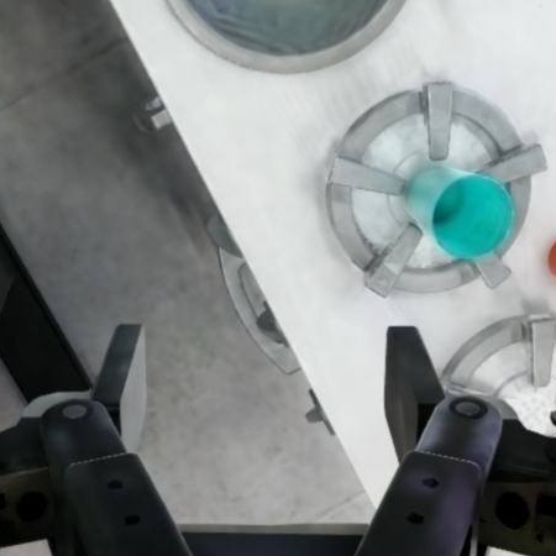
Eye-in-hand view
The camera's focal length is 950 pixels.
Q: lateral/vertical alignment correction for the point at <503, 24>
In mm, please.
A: right by 156 mm / up by 30 mm
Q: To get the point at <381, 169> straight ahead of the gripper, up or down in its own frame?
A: down
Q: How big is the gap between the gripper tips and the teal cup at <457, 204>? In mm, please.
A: 404 mm
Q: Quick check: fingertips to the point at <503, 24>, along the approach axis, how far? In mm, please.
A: 404 mm
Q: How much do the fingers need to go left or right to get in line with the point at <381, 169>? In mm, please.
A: right by 78 mm
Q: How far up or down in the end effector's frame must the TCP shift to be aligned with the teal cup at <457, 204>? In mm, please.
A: down by 79 mm
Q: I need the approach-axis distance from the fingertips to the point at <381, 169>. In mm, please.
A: 364 mm
